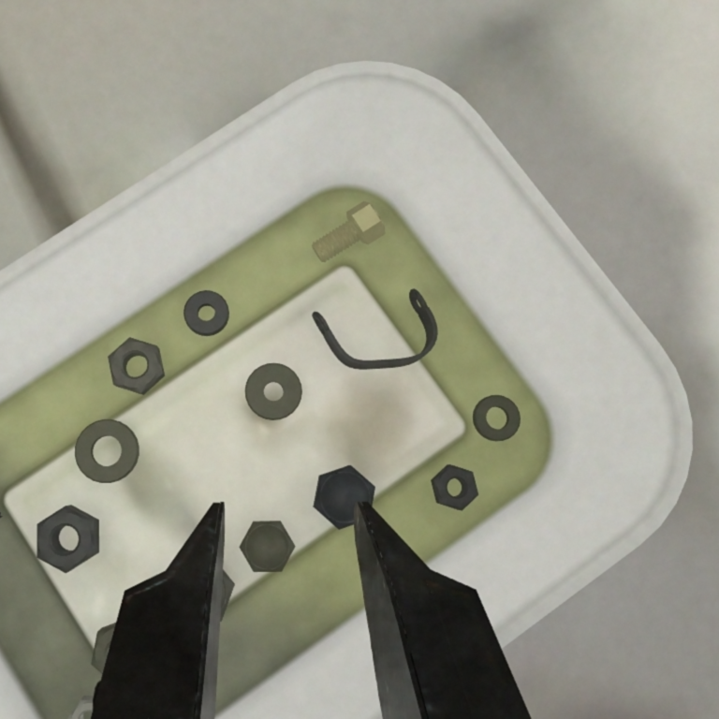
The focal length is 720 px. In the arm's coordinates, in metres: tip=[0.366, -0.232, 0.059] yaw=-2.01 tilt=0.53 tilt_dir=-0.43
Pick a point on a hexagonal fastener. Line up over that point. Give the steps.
Hexagonal fastener: at (264, 538)
Spot straight below the gripper: (280, 499)
Offset right in the image ≈ -0.004 m
Offset up in the image ≈ -0.010 m
Image right, in the arm's axes = (cos(yaw), sin(yaw)) = (cos(-2.01), sin(-2.01)) = (-0.425, -0.905)
Image up, in the arm's axes = (-sin(yaw), cos(yaw)) = (0.905, -0.425)
Move = offset right × image right + offset up × image up = -0.004 × (-0.425, -0.905) + (-0.010) × (0.905, -0.425) = (-0.007, 0.008) m
New position = tip + move = (0.366, -0.232) + (-0.007, 0.008) = (0.359, -0.224) m
Length of the move = √((-0.007)² + 0.008²) = 0.011 m
Lined up before moving (within 0.02 m)? 0.011 < 0.02, so yes
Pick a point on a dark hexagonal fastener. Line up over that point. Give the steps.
Dark hexagonal fastener: at (341, 484)
Spot straight below the gripper: (280, 499)
Offset right in the image ≈ 0.015 m
Offset up in the image ≈ 0.005 m
Image right, in the arm's axes = (cos(yaw), sin(yaw)) = (cos(-2.01), sin(-2.01)) = (-0.425, -0.905)
Image up, in the arm's axes = (-sin(yaw), cos(yaw)) = (0.905, -0.425)
Move = offset right × image right + offset up × image up = 0.015 × (-0.425, -0.905) + 0.005 × (0.905, -0.425) = (-0.002, -0.016) m
New position = tip + move = (0.366, -0.232) + (-0.002, -0.016) = (0.364, -0.248) m
Length of the move = √((-0.002)² + (-0.016)²) = 0.016 m
Lined up before moving (within 0.02 m)? 0.016 < 0.02, so yes
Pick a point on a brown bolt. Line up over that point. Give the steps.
Brown bolt: at (366, 228)
Spot straight below the gripper: (280, 499)
Offset right in the image ≈ 0.024 m
Offset up in the image ≈ 0.075 m
Image right, in the arm's axes = (cos(yaw), sin(yaw)) = (cos(-2.01), sin(-2.01)) = (-0.425, -0.905)
Image up, in the arm's axes = (-sin(yaw), cos(yaw)) = (0.905, -0.425)
Move = offset right × image right + offset up × image up = 0.024 × (-0.425, -0.905) + 0.075 × (0.905, -0.425) = (0.058, -0.054) m
New position = tip + move = (0.366, -0.232) + (0.058, -0.054) = (0.424, -0.286) m
Length of the move = √(0.058² + (-0.054)²) = 0.079 m
Lined up before moving (within 0.02 m)? 0.079 ≥ 0.02, so no
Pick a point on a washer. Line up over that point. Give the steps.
Washer: at (290, 395)
Spot straight below the gripper: (280, 499)
Offset right in the image ≈ 0.003 m
Offset up in the image ≈ 0.029 m
Image right, in the arm's axes = (cos(yaw), sin(yaw)) = (cos(-2.01), sin(-2.01)) = (-0.425, -0.905)
Image up, in the arm's axes = (-sin(yaw), cos(yaw)) = (0.905, -0.425)
Move = offset right × image right + offset up × image up = 0.003 × (-0.425, -0.905) + 0.029 × (0.905, -0.425) = (0.025, -0.015) m
New position = tip + move = (0.366, -0.232) + (0.025, -0.015) = (0.391, -0.247) m
Length of the move = √(0.025² + (-0.015)²) = 0.029 m
Lined up before moving (within 0.02 m)? 0.029 ≥ 0.02, so no
